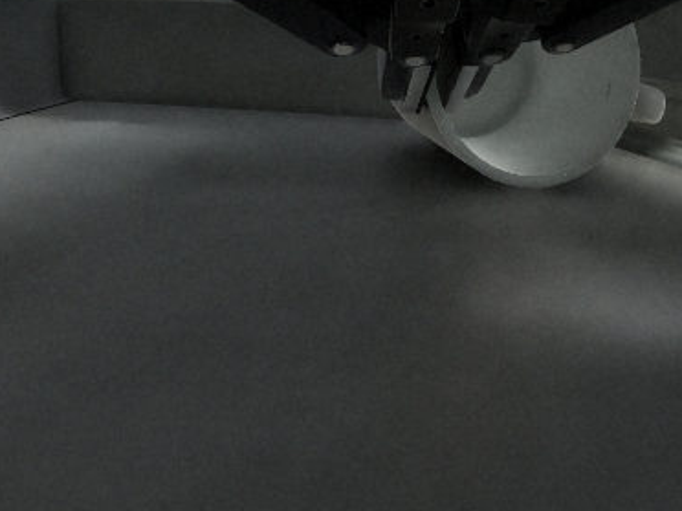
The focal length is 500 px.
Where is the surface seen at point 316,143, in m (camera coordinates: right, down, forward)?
(-0.010, -0.046, 0.202)

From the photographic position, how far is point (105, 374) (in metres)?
0.051

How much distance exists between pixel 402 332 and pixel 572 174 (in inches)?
4.60

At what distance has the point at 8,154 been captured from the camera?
13.2cm

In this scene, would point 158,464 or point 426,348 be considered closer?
point 158,464

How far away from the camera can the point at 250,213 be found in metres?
0.109

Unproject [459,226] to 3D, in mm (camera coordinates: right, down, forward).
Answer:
(27, -6, 114)

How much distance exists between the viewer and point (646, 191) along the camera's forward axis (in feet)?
0.549

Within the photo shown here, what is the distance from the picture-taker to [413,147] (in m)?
0.215

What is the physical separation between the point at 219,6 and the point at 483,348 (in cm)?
27.6

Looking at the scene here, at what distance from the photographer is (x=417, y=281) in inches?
3.30

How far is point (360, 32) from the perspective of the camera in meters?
0.103

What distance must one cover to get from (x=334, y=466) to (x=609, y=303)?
5.9cm

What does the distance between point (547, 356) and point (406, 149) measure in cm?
15.7

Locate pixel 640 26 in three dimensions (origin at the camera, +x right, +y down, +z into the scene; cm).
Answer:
(33.9, -23.4, 44.2)

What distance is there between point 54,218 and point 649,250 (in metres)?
0.133

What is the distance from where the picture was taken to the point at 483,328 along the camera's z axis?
2.75 inches

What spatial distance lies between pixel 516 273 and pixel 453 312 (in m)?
0.022

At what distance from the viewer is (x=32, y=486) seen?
34mm
